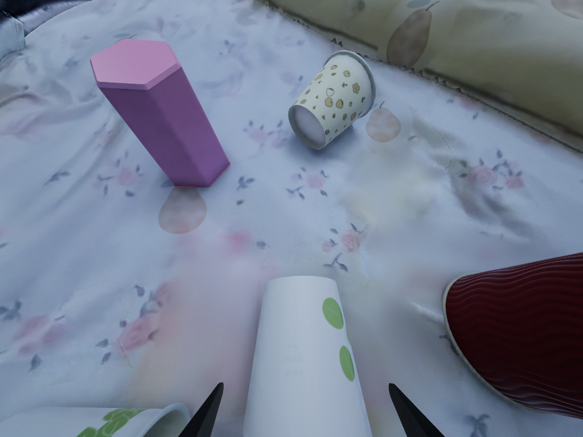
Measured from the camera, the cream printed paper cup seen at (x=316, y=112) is 17.0cm away.
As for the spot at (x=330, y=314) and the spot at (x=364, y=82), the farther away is the spot at (x=364, y=82).
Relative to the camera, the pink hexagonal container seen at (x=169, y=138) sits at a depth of 13.9cm.
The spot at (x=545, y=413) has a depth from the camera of 11.6cm.
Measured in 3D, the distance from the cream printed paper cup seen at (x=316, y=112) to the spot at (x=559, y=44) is 25.3cm.
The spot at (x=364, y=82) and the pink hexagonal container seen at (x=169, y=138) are 18.1cm apart.
